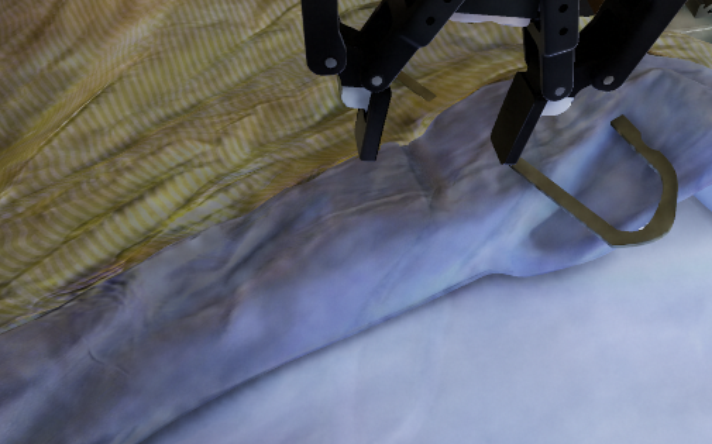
From the spot at (241, 250), how far is the coat hanger at (626, 130), in millimeters? Reply in plain English. Somewhere around 274 millimeters.
From the camera, how far is the coat hanger at (626, 130), in millimeters? Reply in plain English. Depth: 339 millimeters.
Tell me how far into the scene the spot at (7, 331) sits, measured from the camera. [millimeters] Reply in plain English. 367 millimeters, roughly.
Next: depth of the spot at (145, 158) minus depth of the spot at (241, 250). [millimeters] Reply in plain English. 58 millimeters behind.
Compared with the spot at (684, 395), is the spot at (96, 238) farther from the camera? Reply YES or NO. YES
